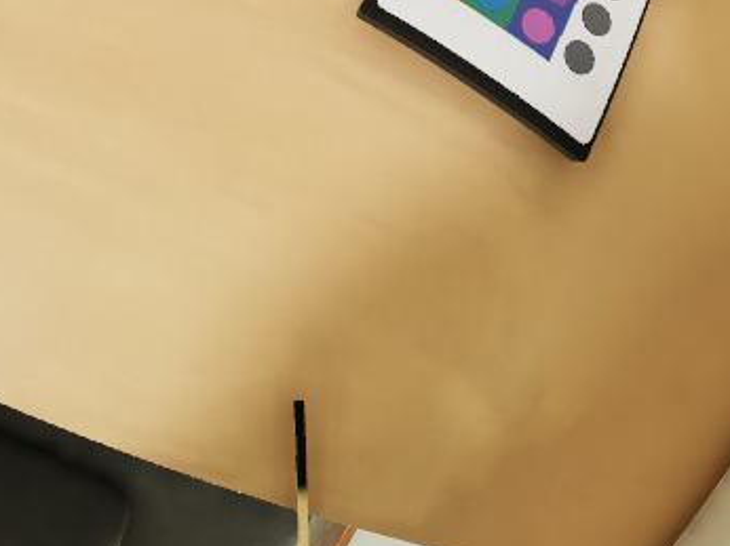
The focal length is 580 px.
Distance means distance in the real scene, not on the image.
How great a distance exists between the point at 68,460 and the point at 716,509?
0.408 meters

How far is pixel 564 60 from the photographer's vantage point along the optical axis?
0.113m

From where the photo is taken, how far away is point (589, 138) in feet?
0.385

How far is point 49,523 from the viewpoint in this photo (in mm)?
306

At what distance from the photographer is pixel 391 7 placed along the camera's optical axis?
105 millimetres

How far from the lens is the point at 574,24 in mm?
112

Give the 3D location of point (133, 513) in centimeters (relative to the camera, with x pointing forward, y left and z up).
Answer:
(39.4, 17.3, -18.5)

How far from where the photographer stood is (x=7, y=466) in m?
0.334

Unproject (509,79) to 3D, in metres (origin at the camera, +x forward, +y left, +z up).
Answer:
(0.112, -0.030, 0.039)

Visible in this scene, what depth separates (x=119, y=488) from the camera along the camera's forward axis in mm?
388

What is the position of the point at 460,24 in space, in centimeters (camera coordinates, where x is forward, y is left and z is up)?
(10.8, -2.0, 4.9)

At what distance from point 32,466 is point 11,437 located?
36 millimetres

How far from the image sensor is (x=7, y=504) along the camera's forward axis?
0.982ft

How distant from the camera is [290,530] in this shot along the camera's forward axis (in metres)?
0.428
